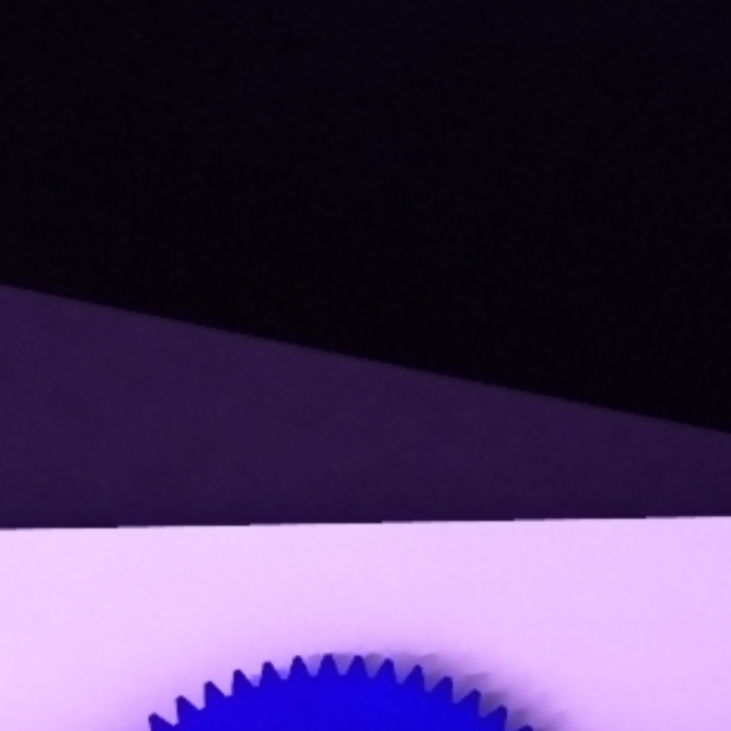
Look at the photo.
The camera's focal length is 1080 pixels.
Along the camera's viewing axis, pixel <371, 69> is 24.0 in out.
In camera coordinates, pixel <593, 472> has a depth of 5.6 in.
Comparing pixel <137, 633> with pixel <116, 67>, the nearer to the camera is pixel <137, 633>.
